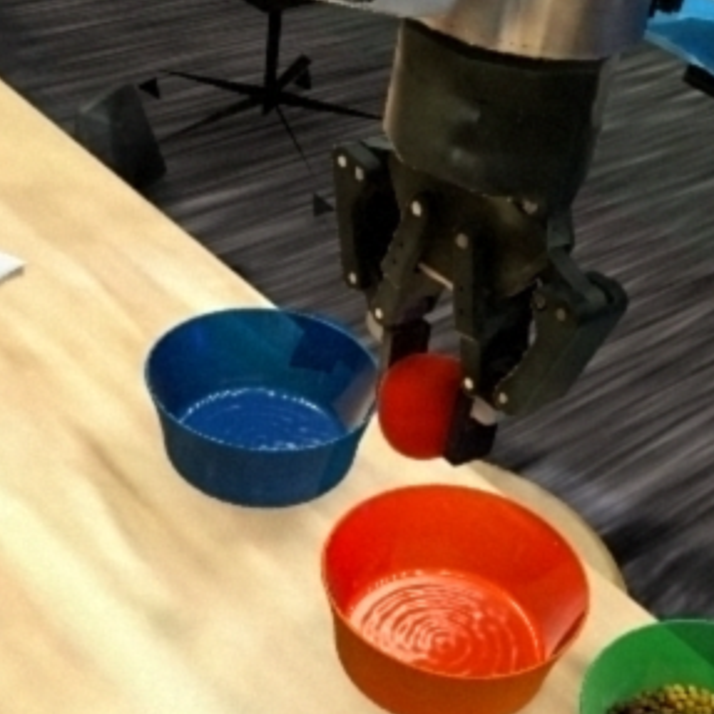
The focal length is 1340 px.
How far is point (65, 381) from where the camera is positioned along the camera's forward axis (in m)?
0.744

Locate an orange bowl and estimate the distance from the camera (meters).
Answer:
[513,595], 0.639 meters

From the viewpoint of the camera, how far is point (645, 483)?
89.80 inches

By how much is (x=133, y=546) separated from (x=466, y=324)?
23.8 cm

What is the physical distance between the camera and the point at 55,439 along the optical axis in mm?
705

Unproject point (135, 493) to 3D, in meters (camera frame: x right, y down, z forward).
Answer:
(-0.111, 0.069, 0.678)

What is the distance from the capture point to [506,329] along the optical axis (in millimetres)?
503

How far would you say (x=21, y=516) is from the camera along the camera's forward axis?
2.155 ft

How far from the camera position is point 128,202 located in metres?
0.903

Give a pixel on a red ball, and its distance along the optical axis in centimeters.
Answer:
(414, 424), 53.2 centimeters

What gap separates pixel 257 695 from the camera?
58.2cm

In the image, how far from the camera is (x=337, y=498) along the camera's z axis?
691 millimetres

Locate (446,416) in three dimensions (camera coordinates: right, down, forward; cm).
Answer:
(3.6, 2.4, 53.0)

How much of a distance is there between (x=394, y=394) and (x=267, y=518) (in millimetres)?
164

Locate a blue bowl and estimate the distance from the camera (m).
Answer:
[274, 441], 0.716 m

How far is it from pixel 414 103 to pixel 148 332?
37.2 centimetres
